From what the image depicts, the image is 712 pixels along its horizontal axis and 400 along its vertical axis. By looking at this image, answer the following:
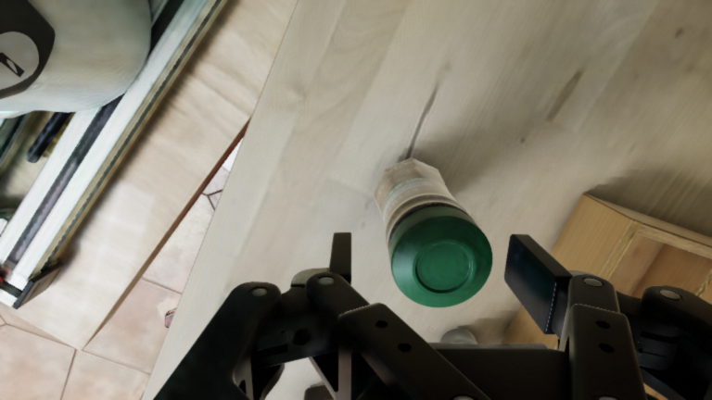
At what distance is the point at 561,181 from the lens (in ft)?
0.88

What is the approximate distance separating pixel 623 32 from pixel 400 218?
0.19m

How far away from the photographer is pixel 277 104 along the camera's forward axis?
0.25 meters

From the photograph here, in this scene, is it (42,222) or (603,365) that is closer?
(603,365)

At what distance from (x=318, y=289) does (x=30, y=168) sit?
381 mm

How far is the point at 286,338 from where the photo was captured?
11.2 cm

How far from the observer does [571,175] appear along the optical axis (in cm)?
26.7

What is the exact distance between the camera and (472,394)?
71mm

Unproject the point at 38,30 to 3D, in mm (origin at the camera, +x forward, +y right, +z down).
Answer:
(201, -160, -86)

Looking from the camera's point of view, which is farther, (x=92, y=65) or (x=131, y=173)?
(x=131, y=173)

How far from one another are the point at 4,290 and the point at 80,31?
267 millimetres

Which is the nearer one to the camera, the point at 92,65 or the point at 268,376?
the point at 268,376

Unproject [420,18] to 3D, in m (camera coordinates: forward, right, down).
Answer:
(0.238, 0.038, -0.109)

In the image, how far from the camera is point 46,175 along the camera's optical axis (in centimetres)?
32.5

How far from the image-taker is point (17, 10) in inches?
7.31

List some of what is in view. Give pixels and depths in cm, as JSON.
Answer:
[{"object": "spice jar", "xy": [396, 205], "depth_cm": 19.1}]

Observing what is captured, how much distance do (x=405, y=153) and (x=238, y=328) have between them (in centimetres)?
18.9

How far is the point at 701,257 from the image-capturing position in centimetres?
24.5
